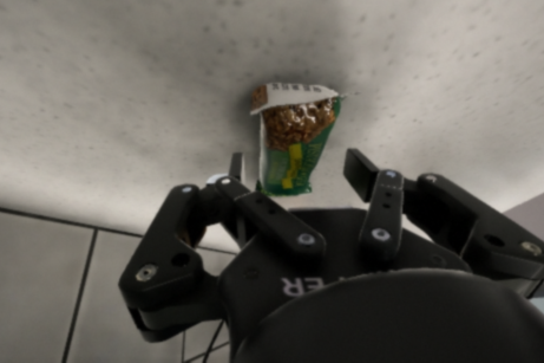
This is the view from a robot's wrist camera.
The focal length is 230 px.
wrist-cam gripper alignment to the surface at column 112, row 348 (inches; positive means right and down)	[-9, 11]
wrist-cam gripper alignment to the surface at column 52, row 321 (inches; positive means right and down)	[-10, 8]
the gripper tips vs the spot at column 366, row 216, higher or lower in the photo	higher
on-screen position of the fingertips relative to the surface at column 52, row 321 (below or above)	above
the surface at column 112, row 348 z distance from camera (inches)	12
